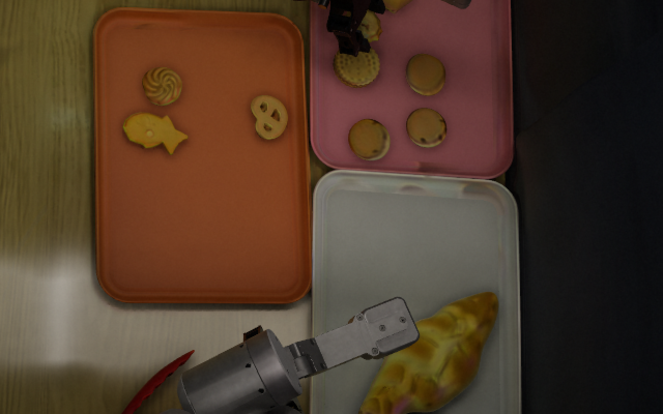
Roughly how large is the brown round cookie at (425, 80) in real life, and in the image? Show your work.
True size: about 4.6 cm
Opposite edges: (425, 53), (425, 96)
Size in the image = 96 - 53 = 43 px
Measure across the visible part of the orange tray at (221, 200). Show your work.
True size: about 30.2 cm
Opposite edges: (200, 10), (205, 303)
Size in the image = sqrt((205 - 200)^2 + (303 - 10)^2) = 293 px
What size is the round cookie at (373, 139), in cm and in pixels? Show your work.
True size: about 4.4 cm
Opposite edges: (348, 139), (390, 139)
Size in the image = 390 - 348 = 42 px
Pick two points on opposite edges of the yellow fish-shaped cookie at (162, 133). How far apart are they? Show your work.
True size: about 6.5 cm
Opposite edges: (123, 123), (186, 139)
Size in the image = sqrt((186 - 123)^2 + (139 - 123)^2) = 65 px
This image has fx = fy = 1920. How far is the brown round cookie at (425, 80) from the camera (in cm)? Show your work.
Distance from the camera = focal length * true size / size in the image = 1920 * 4.6 / 43 = 205.4 cm
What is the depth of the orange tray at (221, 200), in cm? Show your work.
Distance from the camera = focal length * true size / size in the image = 1920 * 30.2 / 293 = 197.9 cm
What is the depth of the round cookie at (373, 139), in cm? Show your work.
Distance from the camera = focal length * true size / size in the image = 1920 * 4.4 / 42 = 201.1 cm
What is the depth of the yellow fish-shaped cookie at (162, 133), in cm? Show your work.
Distance from the camera = focal length * true size / size in the image = 1920 * 6.5 / 65 = 192.0 cm
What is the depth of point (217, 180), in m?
1.92
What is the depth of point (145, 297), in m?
1.86
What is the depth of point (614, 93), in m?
1.64
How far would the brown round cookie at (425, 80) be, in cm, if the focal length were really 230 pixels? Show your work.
Distance from the camera = focal length * true size / size in the image = 230 * 4.6 / 43 = 24.6 cm
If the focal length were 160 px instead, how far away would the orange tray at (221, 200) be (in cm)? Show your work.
Distance from the camera = focal length * true size / size in the image = 160 * 30.2 / 293 = 16.5 cm
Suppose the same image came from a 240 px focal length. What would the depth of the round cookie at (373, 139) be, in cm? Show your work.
Distance from the camera = focal length * true size / size in the image = 240 * 4.4 / 42 = 25.1 cm
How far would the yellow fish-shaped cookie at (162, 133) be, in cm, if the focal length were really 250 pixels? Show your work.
Distance from the camera = focal length * true size / size in the image = 250 * 6.5 / 65 = 25.0 cm
